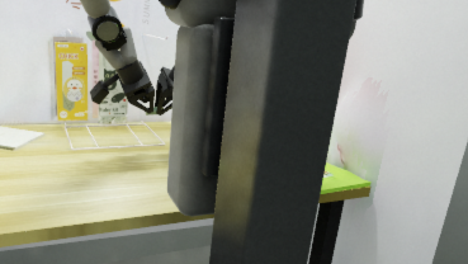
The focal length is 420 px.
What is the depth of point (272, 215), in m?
0.51
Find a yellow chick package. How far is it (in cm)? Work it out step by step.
Position in the image: (70, 52)
Endpoints: (56, 75), (88, 75)
Size in the image = 88 - 56 = 32 px
Real size ≈ 8.2 cm
Distance from the camera = focal length · real size / size in the image = 420 · 8.2 / 32 = 107.6 cm
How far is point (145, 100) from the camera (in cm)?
107.5
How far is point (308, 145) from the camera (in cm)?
49.8
